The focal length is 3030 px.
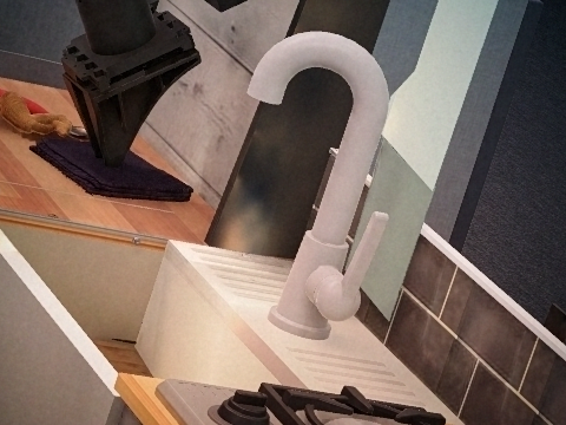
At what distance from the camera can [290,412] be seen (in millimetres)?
2031

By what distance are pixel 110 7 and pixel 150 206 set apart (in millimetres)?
169

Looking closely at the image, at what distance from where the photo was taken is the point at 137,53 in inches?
96.73

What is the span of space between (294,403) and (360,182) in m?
0.268

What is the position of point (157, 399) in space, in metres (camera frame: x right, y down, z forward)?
(-0.085, 0.126, 2.039)

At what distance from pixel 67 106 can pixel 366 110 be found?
0.533 m

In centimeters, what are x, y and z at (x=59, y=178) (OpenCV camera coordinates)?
(-18.3, -2.8, 247.8)

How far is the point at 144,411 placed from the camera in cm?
201.9

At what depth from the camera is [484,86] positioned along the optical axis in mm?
3033

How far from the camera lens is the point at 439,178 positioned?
3.049 metres

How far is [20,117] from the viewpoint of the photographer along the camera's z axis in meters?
2.564

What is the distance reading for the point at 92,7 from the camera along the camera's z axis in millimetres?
2445

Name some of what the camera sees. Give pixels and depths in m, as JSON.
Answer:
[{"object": "tap lever", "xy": [342, 299], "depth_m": 2.234}, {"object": "knob", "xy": [239, 409], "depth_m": 1.996}, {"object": "tap spout", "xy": [347, 58], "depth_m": 2.233}, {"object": "dark purple folded cloth", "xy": [137, 183], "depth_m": 2.493}, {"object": "golden brown chicken wing", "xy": [45, 123], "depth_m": 2.577}]

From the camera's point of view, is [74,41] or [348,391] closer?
[348,391]

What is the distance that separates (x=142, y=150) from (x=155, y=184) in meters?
0.144

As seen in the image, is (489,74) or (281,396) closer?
(281,396)

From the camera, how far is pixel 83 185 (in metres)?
2.469

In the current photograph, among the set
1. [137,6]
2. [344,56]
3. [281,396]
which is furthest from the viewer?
[137,6]
